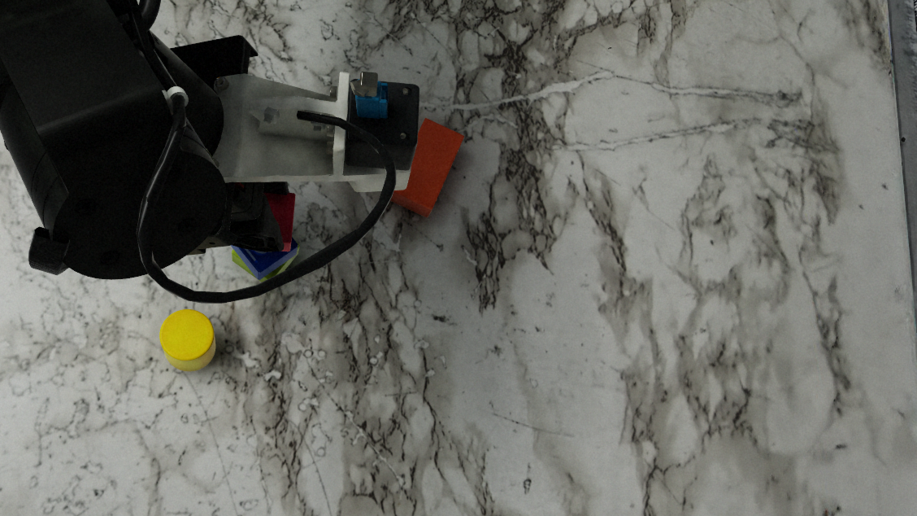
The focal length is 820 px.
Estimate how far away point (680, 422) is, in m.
0.53
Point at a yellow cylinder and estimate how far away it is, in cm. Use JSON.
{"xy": [192, 338], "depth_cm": 45.9}
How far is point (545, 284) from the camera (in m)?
0.54
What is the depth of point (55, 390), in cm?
46.8
